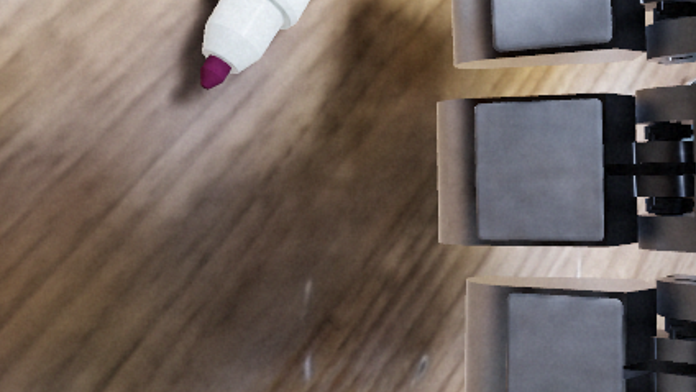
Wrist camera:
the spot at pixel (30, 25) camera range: 13 cm
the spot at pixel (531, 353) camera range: 14 cm
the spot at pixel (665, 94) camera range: 14 cm
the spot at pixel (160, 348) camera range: 15 cm
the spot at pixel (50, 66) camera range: 14 cm
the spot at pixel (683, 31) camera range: 14 cm
